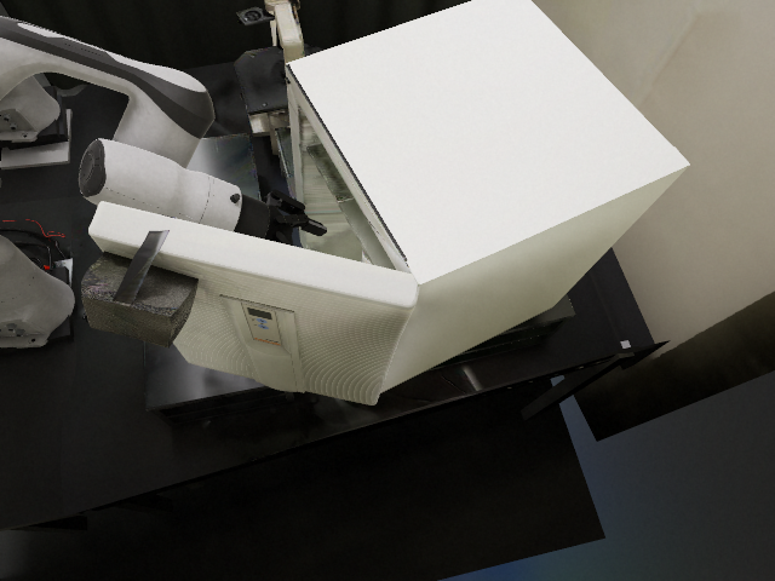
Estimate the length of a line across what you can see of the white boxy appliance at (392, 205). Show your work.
Physical size ≈ 72.8 cm
Edges: (186, 359), (588, 59)
Size in the image = √((588 − 186)² + (359 − 59)²) = 502 px
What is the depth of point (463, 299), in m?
0.663
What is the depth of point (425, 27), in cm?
70.7
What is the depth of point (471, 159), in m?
0.614
